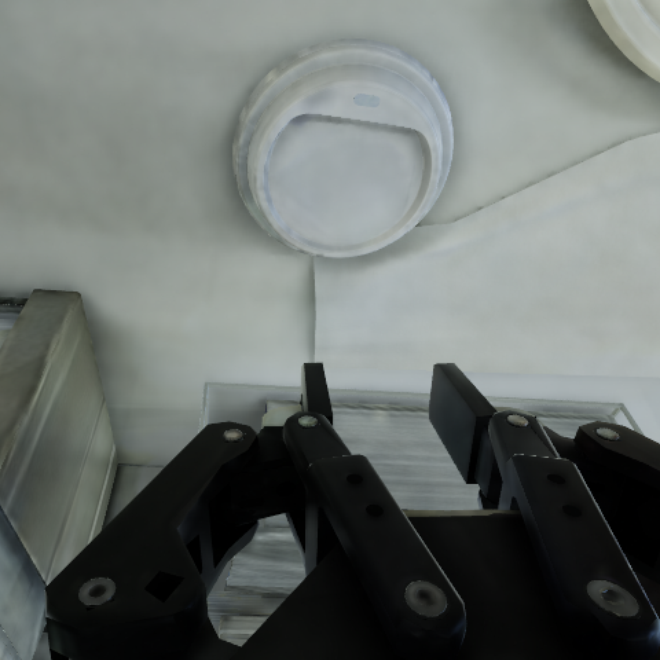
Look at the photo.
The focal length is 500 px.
> Compare the depth of the white plastic lid and the metal napkin holder at x=37, y=458. Which is farther? Tell me briefly.
Looks like the metal napkin holder.
> Find the real distance, not the image one, between the metal napkin holder at x=37, y=458 and the white plastic lid at x=326, y=116. Tell me briefly.
Looks like 186 mm.
> What would you say the width of the white plastic lid is? Tell me briefly.
Approximately 89 mm.
